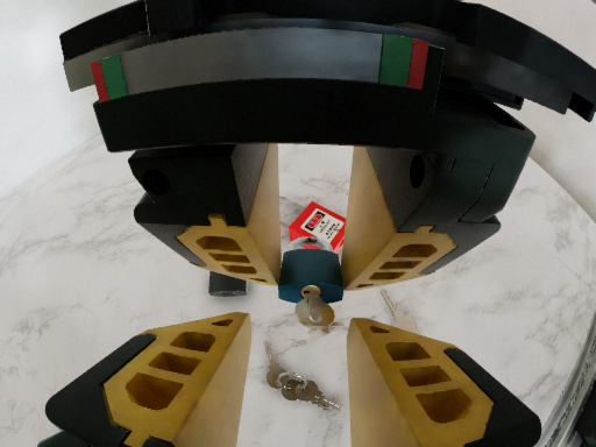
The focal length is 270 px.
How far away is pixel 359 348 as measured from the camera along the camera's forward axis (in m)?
0.073

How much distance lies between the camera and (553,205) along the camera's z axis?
28.5 centimetres

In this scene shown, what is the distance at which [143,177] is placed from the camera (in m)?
0.044

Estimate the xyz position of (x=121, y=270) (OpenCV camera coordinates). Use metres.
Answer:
(-0.178, 0.047, 0.227)

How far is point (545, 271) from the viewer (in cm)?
21.9

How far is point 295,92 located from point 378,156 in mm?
41

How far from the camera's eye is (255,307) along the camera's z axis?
0.210m

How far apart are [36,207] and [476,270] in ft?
1.983

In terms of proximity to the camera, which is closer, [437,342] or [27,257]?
[437,342]

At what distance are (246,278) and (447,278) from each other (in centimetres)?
20.8

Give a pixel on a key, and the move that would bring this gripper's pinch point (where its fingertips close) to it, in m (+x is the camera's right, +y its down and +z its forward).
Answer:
(398, 317), offset (0.082, 0.041, 0.107)

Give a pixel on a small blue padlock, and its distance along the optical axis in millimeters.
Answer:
(296, 264), 106 millimeters

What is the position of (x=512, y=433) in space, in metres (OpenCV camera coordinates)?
(0.036, 0.035, 0.024)

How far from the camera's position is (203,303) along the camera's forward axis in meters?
0.211

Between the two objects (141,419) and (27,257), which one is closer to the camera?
(141,419)

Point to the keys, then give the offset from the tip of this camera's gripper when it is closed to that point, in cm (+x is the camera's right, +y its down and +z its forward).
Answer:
(316, 302), offset (0.5, -0.8, -0.2)

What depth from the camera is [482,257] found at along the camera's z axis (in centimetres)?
23.5

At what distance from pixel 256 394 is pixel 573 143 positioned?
62.7cm

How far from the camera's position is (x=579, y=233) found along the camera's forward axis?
251 mm

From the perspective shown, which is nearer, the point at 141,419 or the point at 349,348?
the point at 141,419
